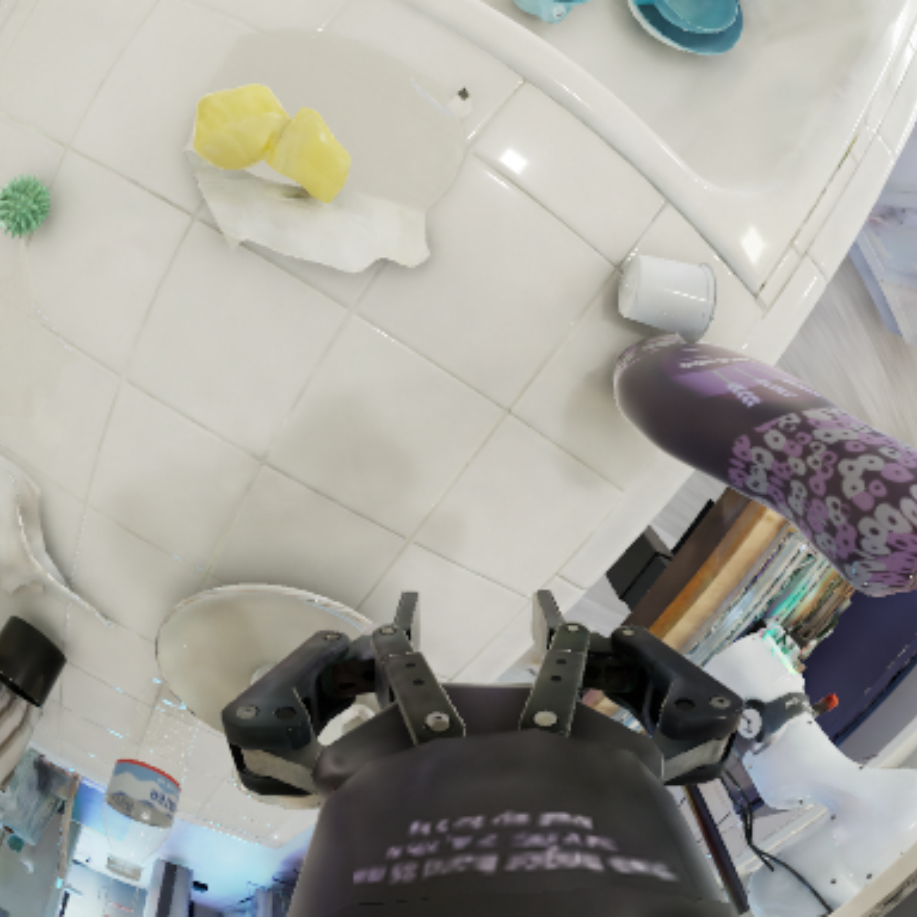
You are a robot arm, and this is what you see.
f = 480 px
**Question:** How far is the small white cup located at x=657, y=290 beyond where the jaws currently end, along the gripper axis? (in cm)
**Answer:** 5 cm.

**Question:** my fingertips and the black measuring cup located at x=32, y=672: how far apart? (in cm)
**Answer:** 41 cm away.

**Question:** Looking through the wrist camera, do I go up or down to face the spot at pixel x=34, y=139 head-on?
**Answer:** Move the hand up.

**Question:** vertical offset of the small white cup located at x=657, y=290 from the tool axis in the tool frame? (in cm)
**Answer:** Nudge it 15 cm up.

**Question:** side-to-side offset of the spot at pixel x=280, y=366 from fingertips
(in cm)
**Answer:** Just about 11 cm to the left.

**Question:** What is the lateral distance, with direction, from the gripper tips to the small white cup located at x=657, y=290? (in cm)
**Answer:** Close to 10 cm to the right.

**Question:** You're looking through the wrist camera. How would you move to aim straight at the spot at pixel x=314, y=397? (in cm)
**Answer:** Shift 9 cm to the left and 9 cm up.

